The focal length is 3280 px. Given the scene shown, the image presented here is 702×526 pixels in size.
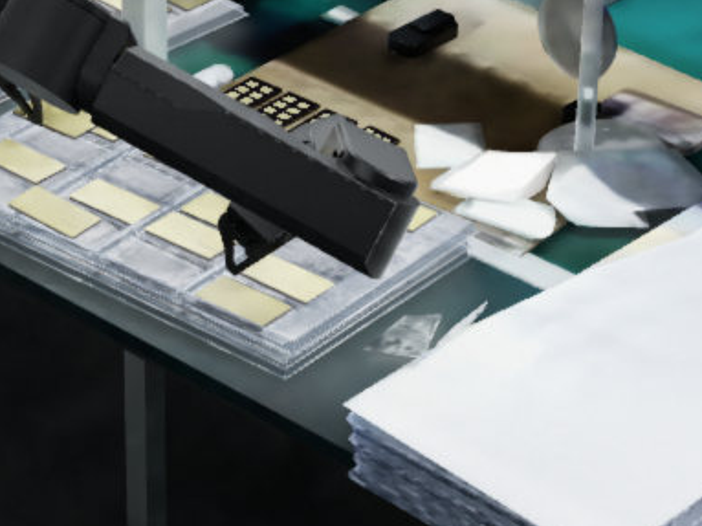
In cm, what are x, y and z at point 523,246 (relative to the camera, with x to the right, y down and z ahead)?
(20.8, -2.0, 396.9)

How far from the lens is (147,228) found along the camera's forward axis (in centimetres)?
389.7

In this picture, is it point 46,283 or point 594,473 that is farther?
point 46,283

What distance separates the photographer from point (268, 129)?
331.1 centimetres

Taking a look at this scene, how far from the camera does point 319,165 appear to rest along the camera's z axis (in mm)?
3288

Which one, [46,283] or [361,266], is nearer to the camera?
[361,266]

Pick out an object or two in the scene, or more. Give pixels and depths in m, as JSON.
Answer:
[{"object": "white wipe", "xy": [488, 211], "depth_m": 4.016}, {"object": "clear film scrap", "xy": [415, 338], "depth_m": 3.802}, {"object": "clear plastic tray", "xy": [173, 189], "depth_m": 3.985}]

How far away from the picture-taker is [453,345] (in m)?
3.606

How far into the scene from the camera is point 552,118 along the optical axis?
166.82 inches

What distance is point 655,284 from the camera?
12.173ft

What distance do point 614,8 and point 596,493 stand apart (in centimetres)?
128.9

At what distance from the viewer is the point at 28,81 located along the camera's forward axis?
3336mm

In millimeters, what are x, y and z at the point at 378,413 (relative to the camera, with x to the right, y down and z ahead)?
(29, 160, 3496)

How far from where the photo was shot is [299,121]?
13.832ft

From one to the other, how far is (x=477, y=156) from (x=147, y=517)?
0.850m

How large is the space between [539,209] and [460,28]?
505mm

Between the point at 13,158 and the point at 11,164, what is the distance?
0.013 metres
